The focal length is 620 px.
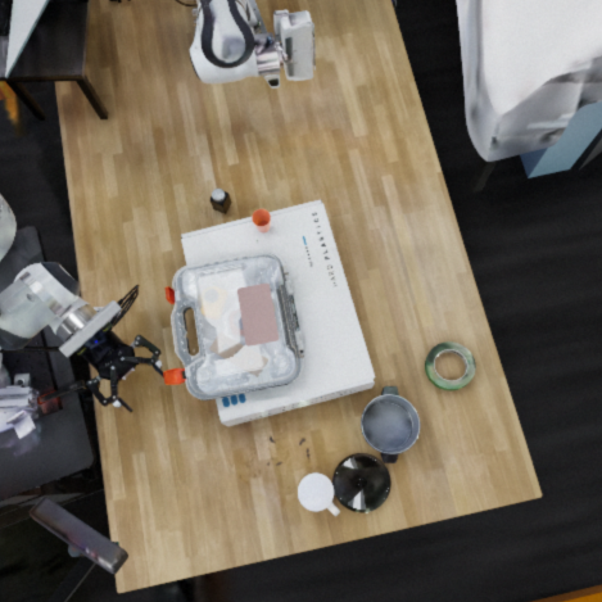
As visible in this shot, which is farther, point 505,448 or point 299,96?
point 299,96

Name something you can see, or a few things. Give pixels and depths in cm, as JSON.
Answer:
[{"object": "gray pot", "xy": [384, 420], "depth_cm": 134.6}, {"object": "green tape roll", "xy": [467, 361], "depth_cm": 135.2}, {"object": "black round lid", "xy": [360, 471], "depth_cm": 130.8}, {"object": "dark furniture", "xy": [49, 48], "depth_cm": 141.3}]

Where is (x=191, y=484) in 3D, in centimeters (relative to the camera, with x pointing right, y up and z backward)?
(-23.5, -39.6, -133.1)

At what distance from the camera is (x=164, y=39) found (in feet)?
5.383

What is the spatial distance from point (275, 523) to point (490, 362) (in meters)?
0.587

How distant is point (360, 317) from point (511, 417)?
1.302ft

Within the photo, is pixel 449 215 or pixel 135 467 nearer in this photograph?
pixel 135 467

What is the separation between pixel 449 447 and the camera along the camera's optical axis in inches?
52.25

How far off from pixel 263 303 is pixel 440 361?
1.423 ft

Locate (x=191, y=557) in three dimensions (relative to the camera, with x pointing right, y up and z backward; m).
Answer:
(-0.228, -0.537, -1.291)

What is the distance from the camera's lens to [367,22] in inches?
64.07

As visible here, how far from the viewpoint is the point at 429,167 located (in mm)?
1507

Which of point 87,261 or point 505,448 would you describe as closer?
point 505,448

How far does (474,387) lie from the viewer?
4.460 feet

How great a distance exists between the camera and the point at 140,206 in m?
1.514

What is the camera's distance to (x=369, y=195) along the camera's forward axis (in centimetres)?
149.4

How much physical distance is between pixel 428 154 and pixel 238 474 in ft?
2.888

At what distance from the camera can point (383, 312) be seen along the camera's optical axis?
1.414 metres
